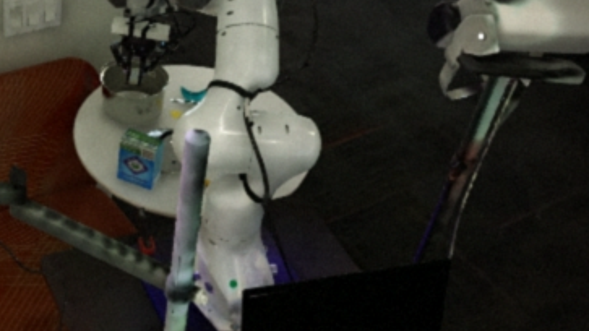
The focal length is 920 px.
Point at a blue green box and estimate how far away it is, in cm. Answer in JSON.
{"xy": [138, 166], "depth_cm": 213.4}
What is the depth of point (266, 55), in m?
1.57
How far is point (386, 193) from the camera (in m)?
3.36
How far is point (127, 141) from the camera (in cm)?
210.7
